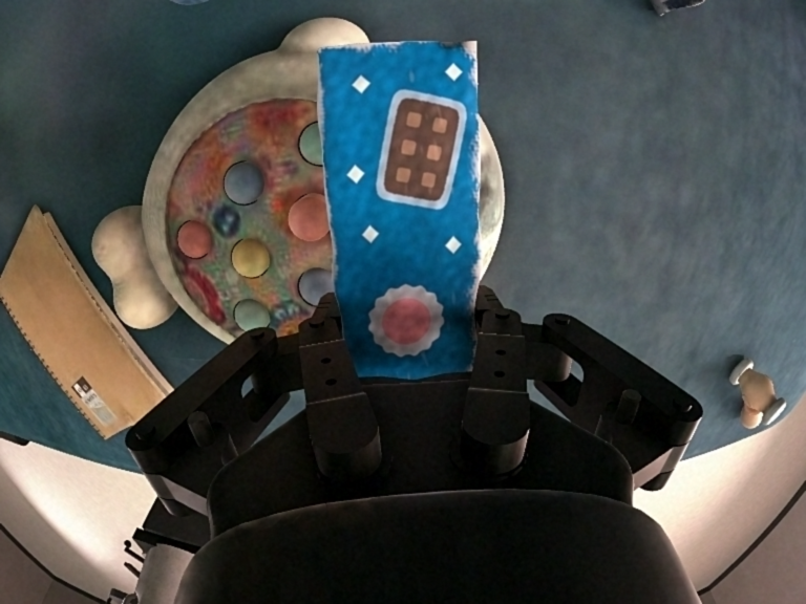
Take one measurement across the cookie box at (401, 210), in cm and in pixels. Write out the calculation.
Physical size ≈ 4.2 cm
Edges: (327, 213), (478, 207)
Apparent size = √((478 - 327)² + (213 - 207)²) = 151 px
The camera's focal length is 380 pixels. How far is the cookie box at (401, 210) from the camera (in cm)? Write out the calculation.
Depth = focal length × physical size / apparent size = 380 × 4.2 / 151 = 10.6 cm
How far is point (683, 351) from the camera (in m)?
0.283
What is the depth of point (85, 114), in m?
0.189
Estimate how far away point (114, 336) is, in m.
0.254
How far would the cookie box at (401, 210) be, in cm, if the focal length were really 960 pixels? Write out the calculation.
Depth = focal length × physical size / apparent size = 960 × 4.2 / 151 = 26.7 cm
